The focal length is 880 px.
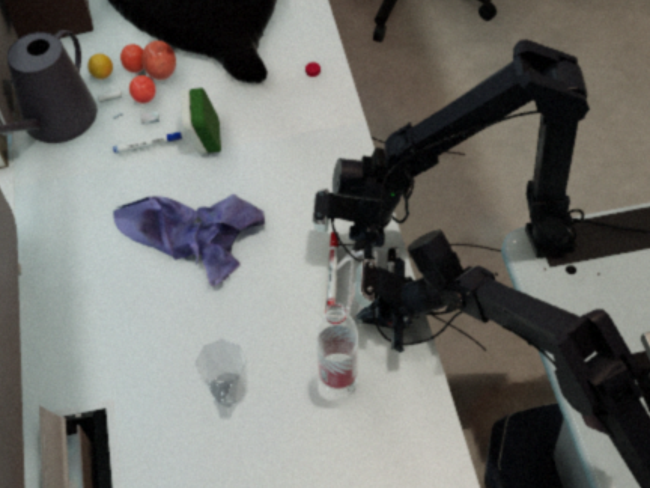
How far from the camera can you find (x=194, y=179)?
1.71m

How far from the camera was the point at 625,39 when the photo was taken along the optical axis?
2.95 meters

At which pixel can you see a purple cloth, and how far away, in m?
(152, 228), 1.594 m

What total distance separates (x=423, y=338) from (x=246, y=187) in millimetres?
459

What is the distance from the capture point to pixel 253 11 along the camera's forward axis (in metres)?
1.90

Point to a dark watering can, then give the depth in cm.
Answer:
[44, 80], 166.6 cm

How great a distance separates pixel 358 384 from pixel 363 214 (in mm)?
282

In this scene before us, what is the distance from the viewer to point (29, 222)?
1.66 m

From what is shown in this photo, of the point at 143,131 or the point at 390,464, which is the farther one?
the point at 143,131

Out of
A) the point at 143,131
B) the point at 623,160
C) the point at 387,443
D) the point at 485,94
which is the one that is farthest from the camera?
the point at 623,160

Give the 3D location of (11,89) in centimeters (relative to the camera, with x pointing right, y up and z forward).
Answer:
(-64.6, 31.7, 182.6)

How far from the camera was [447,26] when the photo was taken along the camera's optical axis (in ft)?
9.90

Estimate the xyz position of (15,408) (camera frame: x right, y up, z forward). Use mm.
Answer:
(-493, -262, 1372)

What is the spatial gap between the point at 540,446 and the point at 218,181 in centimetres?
95.2

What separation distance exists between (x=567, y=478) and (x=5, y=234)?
1.26 metres

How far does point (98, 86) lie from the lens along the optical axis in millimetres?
1862

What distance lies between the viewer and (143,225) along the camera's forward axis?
1.61 metres

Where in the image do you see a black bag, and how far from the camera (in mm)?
[239,5], 1903 mm

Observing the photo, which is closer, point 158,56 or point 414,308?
point 414,308

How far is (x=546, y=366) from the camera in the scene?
1.46 meters
